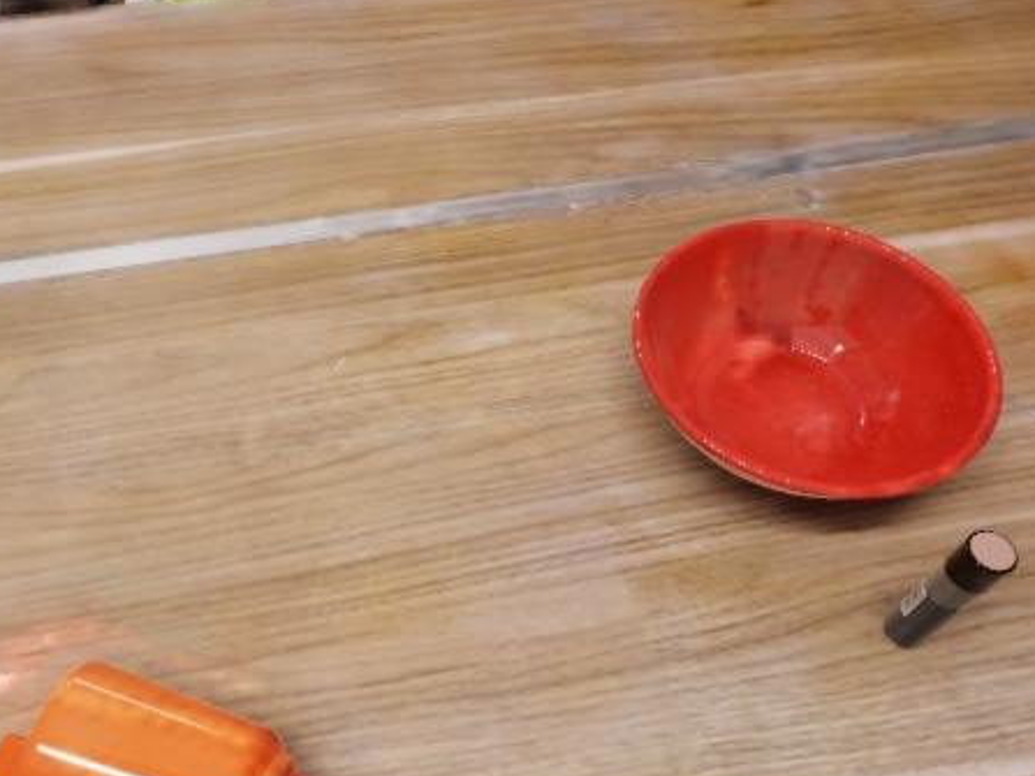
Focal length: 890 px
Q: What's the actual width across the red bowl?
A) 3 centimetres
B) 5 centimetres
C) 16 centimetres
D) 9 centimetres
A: C
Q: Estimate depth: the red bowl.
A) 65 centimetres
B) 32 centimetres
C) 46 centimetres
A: C
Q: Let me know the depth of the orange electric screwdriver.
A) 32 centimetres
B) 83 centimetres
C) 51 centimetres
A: A
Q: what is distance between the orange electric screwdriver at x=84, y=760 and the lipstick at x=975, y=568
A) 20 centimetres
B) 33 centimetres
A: B
